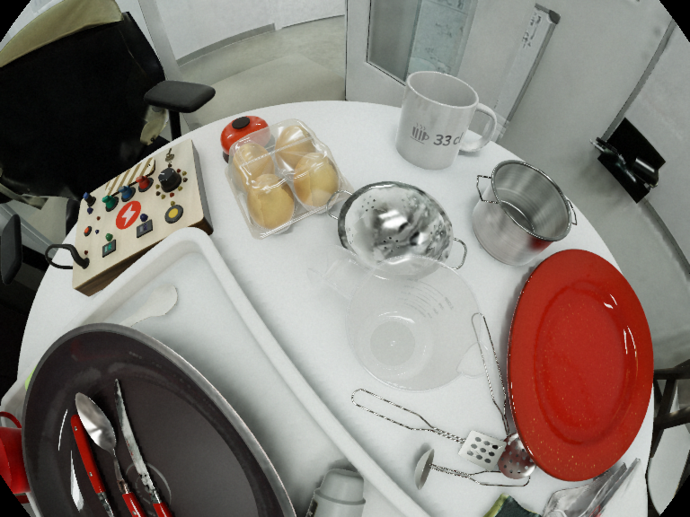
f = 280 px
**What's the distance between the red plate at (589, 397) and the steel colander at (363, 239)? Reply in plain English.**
The red plate at (589, 397) and the steel colander at (363, 239) sit about 12.0 inches from each other.

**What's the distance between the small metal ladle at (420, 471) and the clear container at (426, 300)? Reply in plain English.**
The small metal ladle at (420, 471) and the clear container at (426, 300) sit about 5.2 inches from each other.

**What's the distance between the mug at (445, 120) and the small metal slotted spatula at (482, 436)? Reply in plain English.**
The mug at (445, 120) and the small metal slotted spatula at (482, 436) sit about 11.8 inches from each other.

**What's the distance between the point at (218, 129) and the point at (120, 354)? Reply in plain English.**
The point at (218, 129) and the point at (120, 354) sit about 12.8 inches from each other.

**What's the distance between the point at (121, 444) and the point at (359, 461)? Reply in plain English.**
The point at (121, 444) and the point at (359, 461) sit about 8.9 inches from each other.

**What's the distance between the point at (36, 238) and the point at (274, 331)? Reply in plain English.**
The point at (36, 238) and the point at (274, 331) sit about 65.2 inches from each other.

